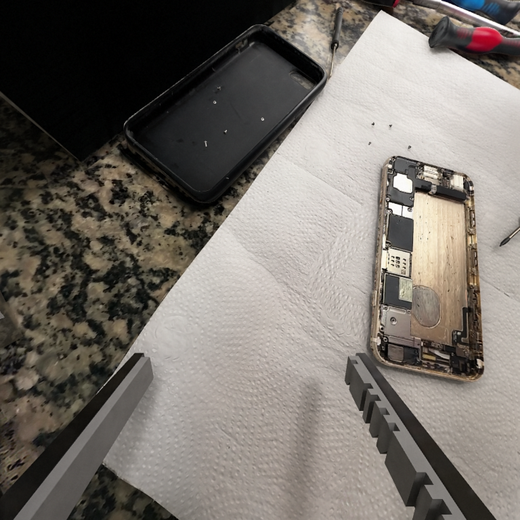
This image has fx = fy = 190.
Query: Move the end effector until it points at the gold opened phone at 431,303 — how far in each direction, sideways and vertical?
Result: Right by 0.110 meters / up by 0.003 meters
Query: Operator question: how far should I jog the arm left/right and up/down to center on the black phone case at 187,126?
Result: Left by 0.045 meters / up by 0.113 meters
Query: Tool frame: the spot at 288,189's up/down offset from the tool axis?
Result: Up by 0.072 meters
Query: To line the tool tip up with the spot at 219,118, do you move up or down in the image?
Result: Up
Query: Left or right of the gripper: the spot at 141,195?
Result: Left
